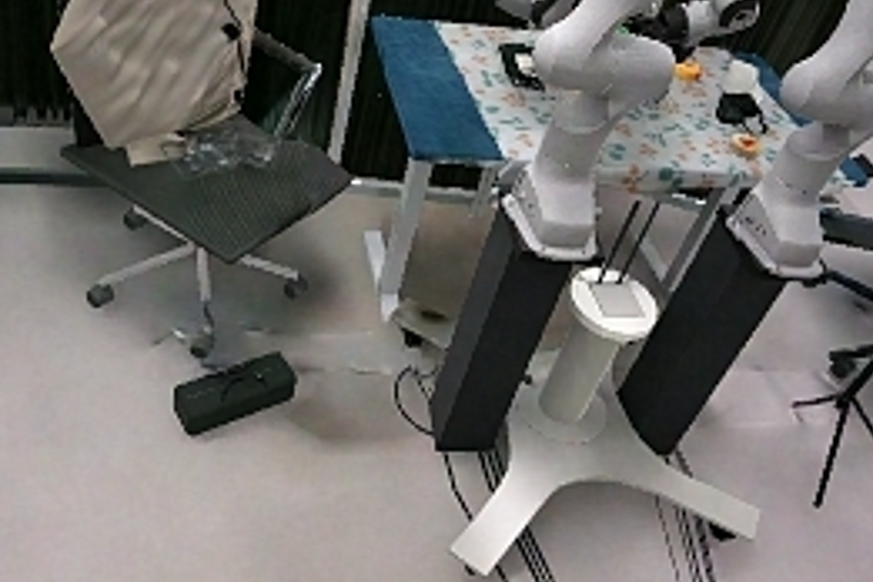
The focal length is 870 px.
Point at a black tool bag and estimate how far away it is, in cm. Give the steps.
Position in the image: (225, 396)
Edge pixels: (176, 414), (290, 370)
Size in the image = √((290 − 176)² + (414 − 370)²) = 122 px
Real size ≈ 28.3 cm
Distance from the camera = focal length × real size / size in the image = 870 × 28.3 / 122 = 201.8 cm
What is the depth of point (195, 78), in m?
2.090
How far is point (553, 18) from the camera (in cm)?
175.1
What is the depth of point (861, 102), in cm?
158.4
